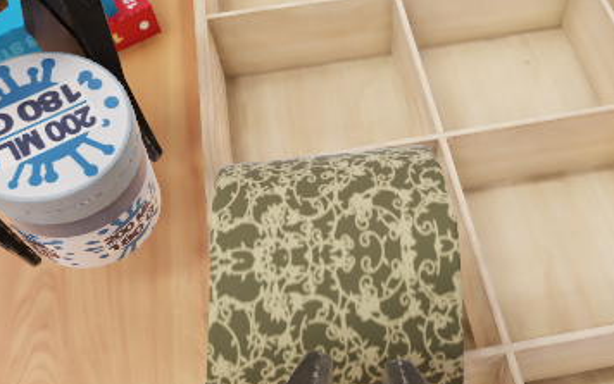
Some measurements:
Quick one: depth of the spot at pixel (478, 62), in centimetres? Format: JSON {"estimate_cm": 39.0}
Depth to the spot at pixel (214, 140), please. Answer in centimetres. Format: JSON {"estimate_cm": 31.4}
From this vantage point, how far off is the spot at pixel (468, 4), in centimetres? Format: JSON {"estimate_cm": 37.7}
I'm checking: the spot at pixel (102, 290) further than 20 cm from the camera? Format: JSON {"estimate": true}
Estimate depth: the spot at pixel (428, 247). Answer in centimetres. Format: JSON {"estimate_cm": 16.9}
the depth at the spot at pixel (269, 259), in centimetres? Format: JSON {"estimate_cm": 17.2}
